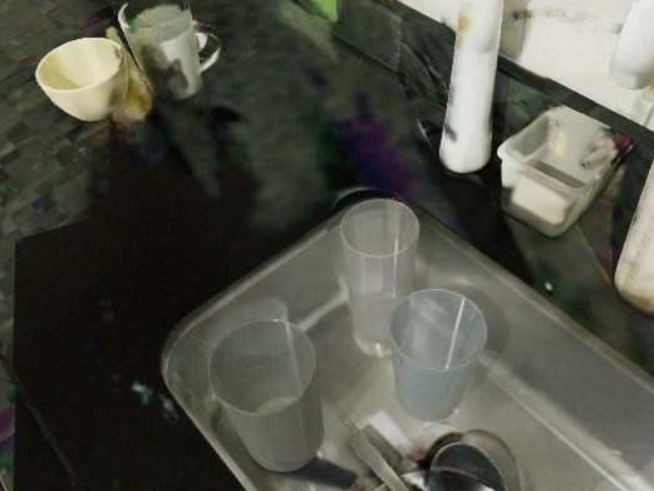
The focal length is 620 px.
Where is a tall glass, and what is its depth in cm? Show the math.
Position in the image: (368, 227)
Edges: (345, 270), (414, 270)
Span in pixels = 414 - 345 = 69 px
Physical span ≈ 6.7 cm
Depth = focal length * physical span / span in pixels = 620 * 6.7 / 69 = 60.2 cm
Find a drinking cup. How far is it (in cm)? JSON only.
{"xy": [437, 339], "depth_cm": 62.2}
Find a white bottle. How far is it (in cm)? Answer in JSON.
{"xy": [457, 134], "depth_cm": 59.6}
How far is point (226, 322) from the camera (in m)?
0.601
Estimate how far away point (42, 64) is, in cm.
71.6
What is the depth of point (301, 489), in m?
0.604
